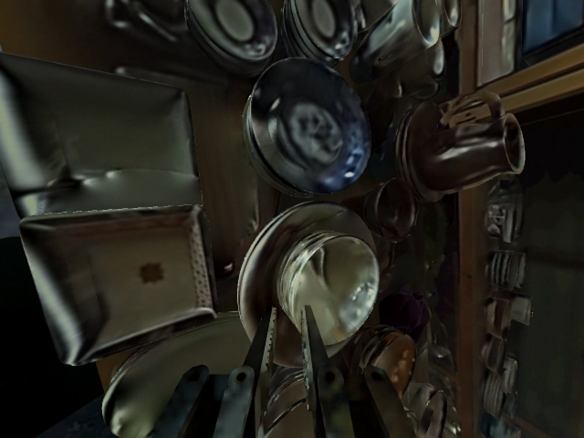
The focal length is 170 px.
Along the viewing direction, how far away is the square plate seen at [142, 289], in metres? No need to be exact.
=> About 0.15 metres.
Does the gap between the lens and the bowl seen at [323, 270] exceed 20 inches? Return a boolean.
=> False
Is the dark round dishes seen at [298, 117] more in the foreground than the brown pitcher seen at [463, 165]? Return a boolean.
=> True
